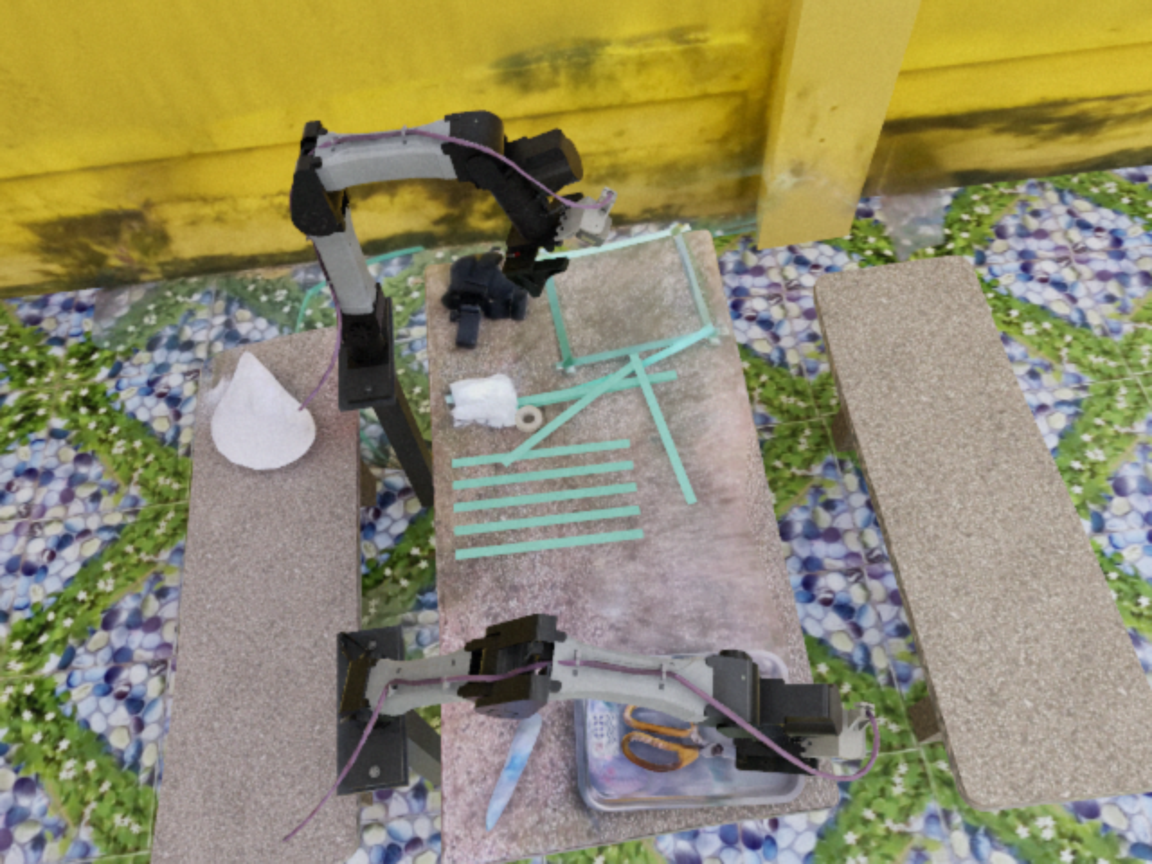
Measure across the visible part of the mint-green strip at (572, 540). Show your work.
Real span: about 29.0 cm
Edges: (455, 554), (642, 533)
Span in the image = sqrt((642 - 455)^2 + (554 - 533)^2) = 188 px
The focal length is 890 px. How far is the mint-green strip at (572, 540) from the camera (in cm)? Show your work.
Distance from the camera = focal length * real span / span in the image = 890 * 29.0 / 188 = 137.3 cm
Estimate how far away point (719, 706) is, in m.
0.935
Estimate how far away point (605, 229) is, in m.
1.226
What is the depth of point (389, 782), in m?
1.198
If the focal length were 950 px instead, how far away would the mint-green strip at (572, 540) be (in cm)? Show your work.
Distance from the camera = focal length * real span / span in the image = 950 * 29.0 / 188 = 146.5 cm
